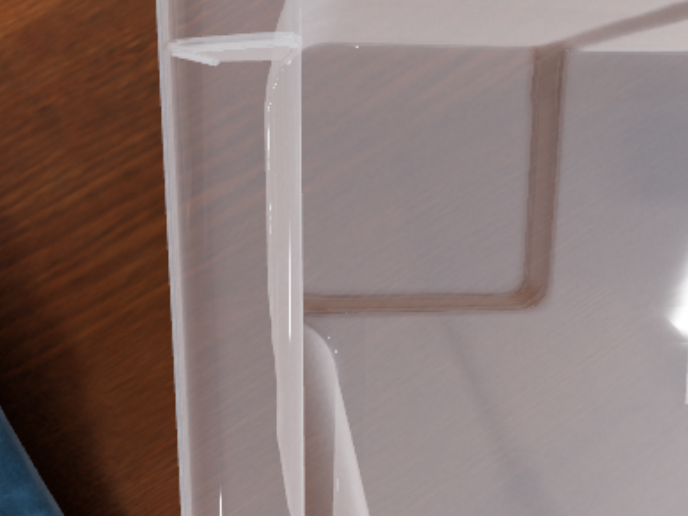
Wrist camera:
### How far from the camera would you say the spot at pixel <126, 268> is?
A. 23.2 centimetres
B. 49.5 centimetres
A

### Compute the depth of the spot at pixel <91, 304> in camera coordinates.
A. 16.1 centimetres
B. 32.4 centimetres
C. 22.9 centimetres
C

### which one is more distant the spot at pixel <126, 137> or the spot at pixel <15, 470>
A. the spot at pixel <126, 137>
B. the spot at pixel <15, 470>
A

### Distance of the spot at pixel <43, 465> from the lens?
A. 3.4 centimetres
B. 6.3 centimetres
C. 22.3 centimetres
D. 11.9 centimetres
C

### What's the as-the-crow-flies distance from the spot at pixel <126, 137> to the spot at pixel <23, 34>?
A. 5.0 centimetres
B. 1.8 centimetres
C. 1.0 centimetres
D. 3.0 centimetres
A

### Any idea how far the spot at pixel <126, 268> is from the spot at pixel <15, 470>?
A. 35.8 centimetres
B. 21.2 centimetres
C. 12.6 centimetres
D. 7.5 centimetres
D

